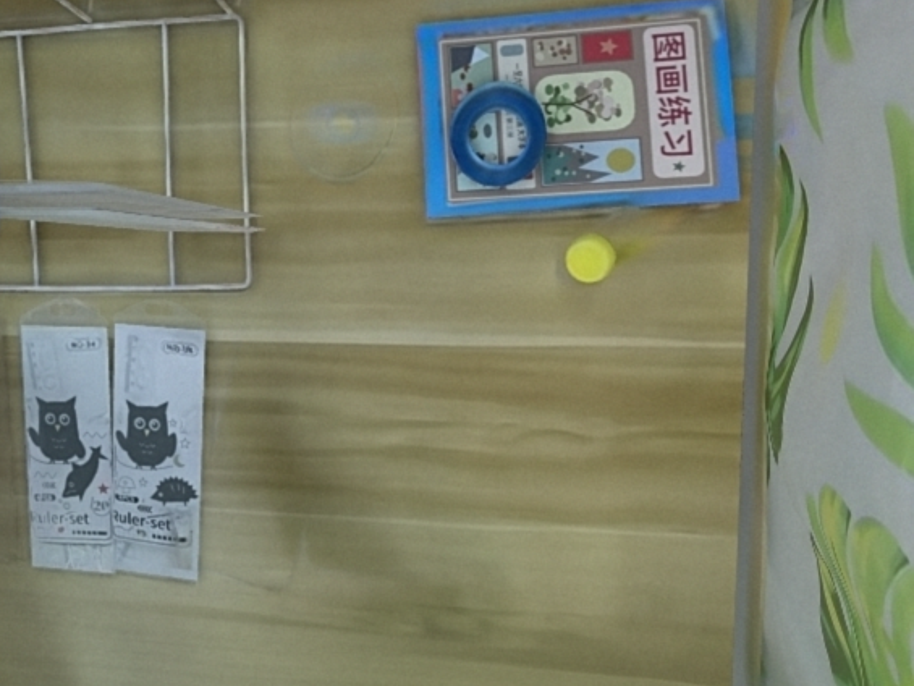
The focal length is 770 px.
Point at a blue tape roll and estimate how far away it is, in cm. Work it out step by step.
Location: (463, 152)
Endpoints: (498, 81), (498, 187)
Apparent size = 187 − 81 = 106 px
Physical size ≈ 7.4 cm
Distance from the camera = focal length × physical size / apparent size = 770 × 7.4 / 106 = 53.8 cm
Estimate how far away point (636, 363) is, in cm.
56.4
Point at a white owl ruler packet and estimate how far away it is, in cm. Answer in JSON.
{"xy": [164, 410], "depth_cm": 62.8}
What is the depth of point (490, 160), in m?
0.559
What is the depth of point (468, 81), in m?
0.555
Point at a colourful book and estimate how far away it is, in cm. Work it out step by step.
Location: (633, 144)
Endpoints: (422, 122), (730, 98)
Apparent size = √((730 − 422)² + (122 − 98)²) = 309 px
Physical size ≈ 21.3 cm
Distance from the camera = focal length × physical size / apparent size = 770 × 21.3 / 309 = 53.1 cm
